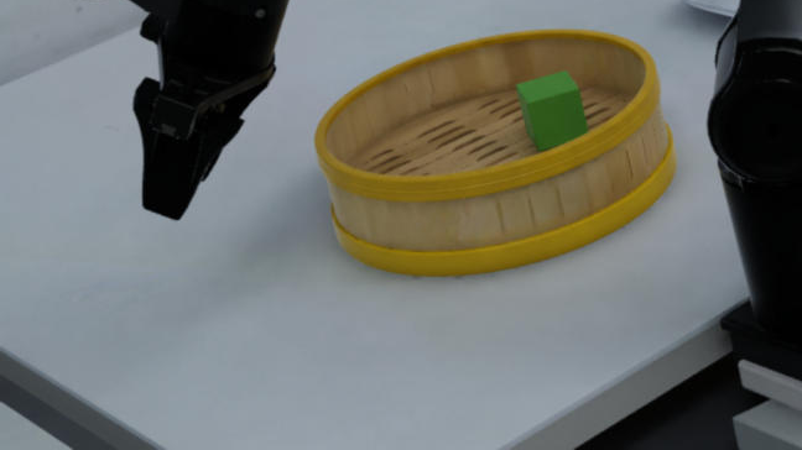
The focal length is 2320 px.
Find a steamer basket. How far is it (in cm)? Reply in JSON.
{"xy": [463, 142], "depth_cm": 143.5}
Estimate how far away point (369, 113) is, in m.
1.462
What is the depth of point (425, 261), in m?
1.321
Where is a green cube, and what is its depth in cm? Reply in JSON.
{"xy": [550, 116], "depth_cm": 138.9}
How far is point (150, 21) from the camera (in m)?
1.194
